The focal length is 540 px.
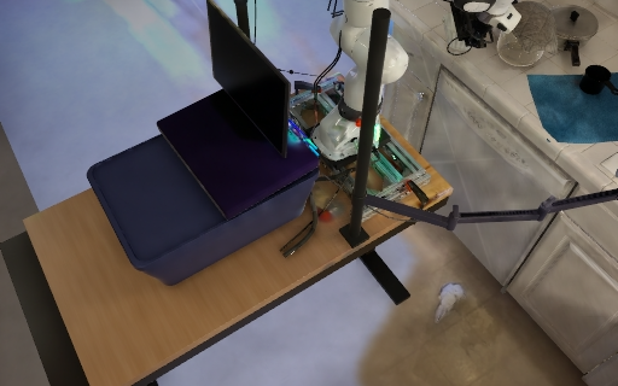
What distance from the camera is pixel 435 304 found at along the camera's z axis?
2.287 meters

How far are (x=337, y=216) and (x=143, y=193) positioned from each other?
1.803 ft

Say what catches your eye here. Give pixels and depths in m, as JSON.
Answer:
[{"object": "black measuring cup", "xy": [592, 81], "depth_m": 1.659}, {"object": "silver pot", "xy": [569, 42], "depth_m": 1.769}, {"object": "cabinet door", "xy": [577, 316], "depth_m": 1.890}, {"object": "laptop computer", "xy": [213, 132], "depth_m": 1.454}, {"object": "plastic storage tub", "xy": [156, 217], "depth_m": 1.355}]

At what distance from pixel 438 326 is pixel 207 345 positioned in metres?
1.148

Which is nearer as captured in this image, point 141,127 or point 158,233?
point 158,233

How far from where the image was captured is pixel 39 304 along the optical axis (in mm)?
1467

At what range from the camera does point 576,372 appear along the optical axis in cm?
211.8

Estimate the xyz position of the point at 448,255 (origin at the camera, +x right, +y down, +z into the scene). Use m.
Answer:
(0.626, 0.279, 2.418)

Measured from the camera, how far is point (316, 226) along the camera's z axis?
1561 millimetres

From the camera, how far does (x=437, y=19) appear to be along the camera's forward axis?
6.320ft

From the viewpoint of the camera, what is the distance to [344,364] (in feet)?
7.057

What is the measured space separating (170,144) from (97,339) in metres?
0.539

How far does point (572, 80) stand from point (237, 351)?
1.592 meters

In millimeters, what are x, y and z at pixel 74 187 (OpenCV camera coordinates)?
(-1163, -27, 2666)

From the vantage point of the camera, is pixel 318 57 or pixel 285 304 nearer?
pixel 285 304

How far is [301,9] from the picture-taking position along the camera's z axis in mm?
3418

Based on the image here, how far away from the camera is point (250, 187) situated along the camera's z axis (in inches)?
53.16

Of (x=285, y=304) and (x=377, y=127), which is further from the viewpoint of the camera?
(x=285, y=304)
